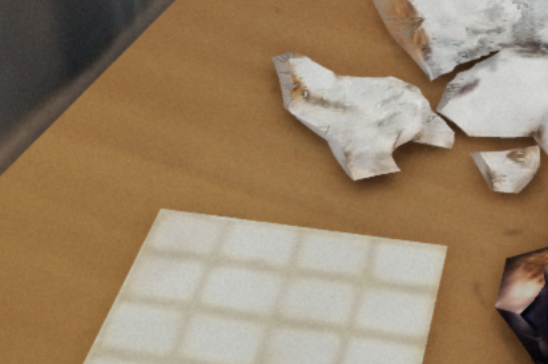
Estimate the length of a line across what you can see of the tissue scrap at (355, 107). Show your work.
Physical span: about 3.9 cm
Edge pixels: (323, 138), (389, 77)
Apparent span = sqrt((389 - 323)^2 + (138 - 77)^2) = 90 px
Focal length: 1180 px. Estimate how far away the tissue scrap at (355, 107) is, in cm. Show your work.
Distance = focal length * physical span / apparent span = 1180 * 3.9 / 90 = 51.1 cm
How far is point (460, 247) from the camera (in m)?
0.474
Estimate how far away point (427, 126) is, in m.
0.515
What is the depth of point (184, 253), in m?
0.467
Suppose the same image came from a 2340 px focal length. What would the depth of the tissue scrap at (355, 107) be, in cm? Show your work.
Distance = focal length * physical span / apparent span = 2340 * 3.9 / 90 = 101.4 cm
